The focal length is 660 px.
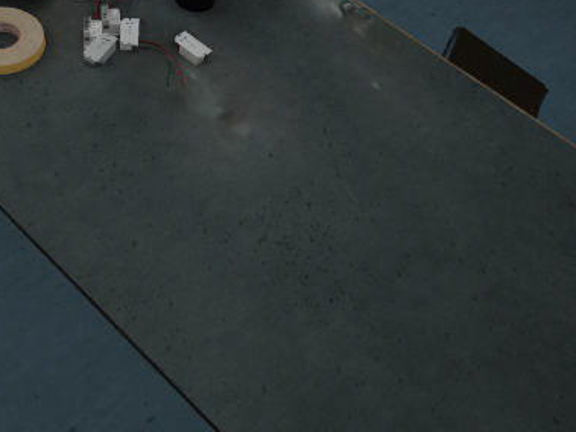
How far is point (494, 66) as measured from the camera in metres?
2.17

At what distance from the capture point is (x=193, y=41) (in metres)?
1.53

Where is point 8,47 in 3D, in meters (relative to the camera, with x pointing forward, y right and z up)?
(1.411, -0.621, 0.375)

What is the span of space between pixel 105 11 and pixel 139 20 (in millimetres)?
84

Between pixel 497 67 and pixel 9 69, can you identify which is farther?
pixel 497 67

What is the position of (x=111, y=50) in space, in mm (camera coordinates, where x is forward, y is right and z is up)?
(1486, -405, 381)

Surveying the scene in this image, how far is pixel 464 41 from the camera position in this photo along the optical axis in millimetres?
2205

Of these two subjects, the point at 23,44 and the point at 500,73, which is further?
the point at 500,73

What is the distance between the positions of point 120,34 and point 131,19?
0.06 m

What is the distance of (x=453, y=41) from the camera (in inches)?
90.43

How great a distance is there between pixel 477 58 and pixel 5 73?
1456 mm

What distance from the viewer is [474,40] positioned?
2219 mm

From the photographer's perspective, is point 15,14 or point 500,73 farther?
point 500,73

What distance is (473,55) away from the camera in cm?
217.6

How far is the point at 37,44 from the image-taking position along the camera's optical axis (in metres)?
1.43

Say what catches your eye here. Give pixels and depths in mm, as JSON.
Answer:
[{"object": "driver", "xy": [104, 41], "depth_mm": 1472}]

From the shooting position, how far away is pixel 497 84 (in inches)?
83.57

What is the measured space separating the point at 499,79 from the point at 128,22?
3.919 feet
